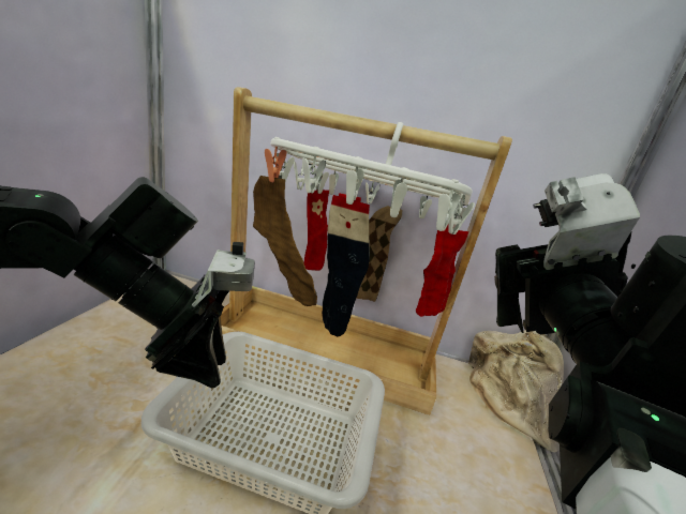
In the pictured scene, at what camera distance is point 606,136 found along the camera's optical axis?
0.736m

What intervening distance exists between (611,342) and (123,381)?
793 millimetres

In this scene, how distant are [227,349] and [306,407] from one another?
7.87 inches

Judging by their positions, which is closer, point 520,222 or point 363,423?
point 363,423

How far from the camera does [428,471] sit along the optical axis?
0.615m

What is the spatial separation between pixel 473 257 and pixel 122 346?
878mm

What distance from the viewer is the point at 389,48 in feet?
2.557

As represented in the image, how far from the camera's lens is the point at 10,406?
587mm

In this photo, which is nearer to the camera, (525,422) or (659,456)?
(659,456)

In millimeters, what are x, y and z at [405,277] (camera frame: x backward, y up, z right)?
(-951, -59, 177)

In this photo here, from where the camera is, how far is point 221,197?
3.301 feet

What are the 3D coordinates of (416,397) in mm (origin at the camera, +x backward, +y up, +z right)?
(-733, -307, 160)

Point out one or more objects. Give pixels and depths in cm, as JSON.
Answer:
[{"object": "red sock", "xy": [443, 243], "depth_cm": 59.8}, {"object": "brown sock", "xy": [284, 244], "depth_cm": 58.5}, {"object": "white plastic basket", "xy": [202, 451], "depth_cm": 46.6}, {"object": "white clip hanger", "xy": [455, 200], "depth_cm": 47.2}, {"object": "navy sock", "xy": [348, 248], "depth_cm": 52.7}]

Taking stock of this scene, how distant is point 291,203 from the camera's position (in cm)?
96.0

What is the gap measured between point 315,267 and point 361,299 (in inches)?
8.46

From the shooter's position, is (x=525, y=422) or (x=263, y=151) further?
(x=263, y=151)

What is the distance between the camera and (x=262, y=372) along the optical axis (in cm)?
71.2

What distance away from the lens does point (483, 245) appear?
872mm
